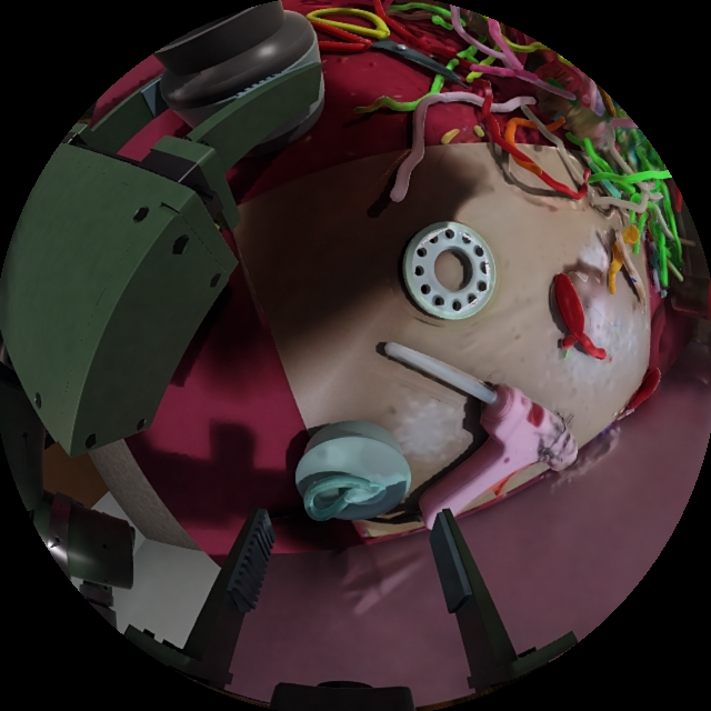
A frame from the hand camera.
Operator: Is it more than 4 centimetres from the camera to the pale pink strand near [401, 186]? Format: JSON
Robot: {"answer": true}
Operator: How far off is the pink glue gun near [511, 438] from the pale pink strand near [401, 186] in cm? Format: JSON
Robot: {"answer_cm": 14.6}
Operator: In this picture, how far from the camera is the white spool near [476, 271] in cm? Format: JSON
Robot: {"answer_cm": 11.8}
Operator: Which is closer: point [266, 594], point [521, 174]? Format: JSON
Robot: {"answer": "point [521, 174]"}
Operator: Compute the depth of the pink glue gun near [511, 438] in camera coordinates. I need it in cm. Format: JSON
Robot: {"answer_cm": 12.0}
